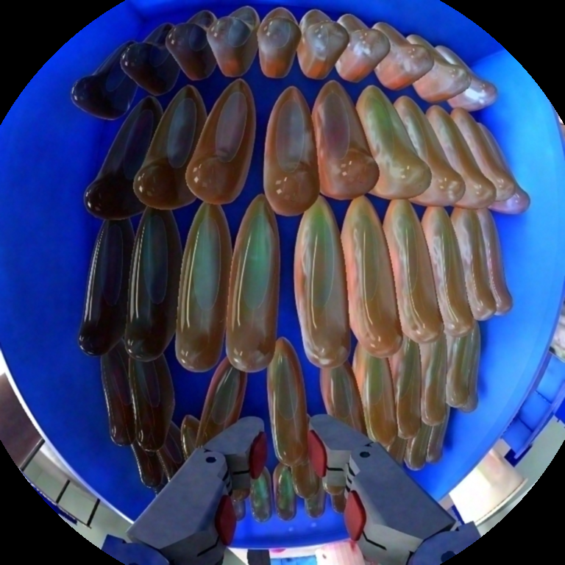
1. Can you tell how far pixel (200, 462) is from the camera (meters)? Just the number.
0.086
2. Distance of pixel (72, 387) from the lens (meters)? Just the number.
0.102
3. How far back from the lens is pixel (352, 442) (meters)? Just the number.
0.105
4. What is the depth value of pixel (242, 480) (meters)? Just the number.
0.098
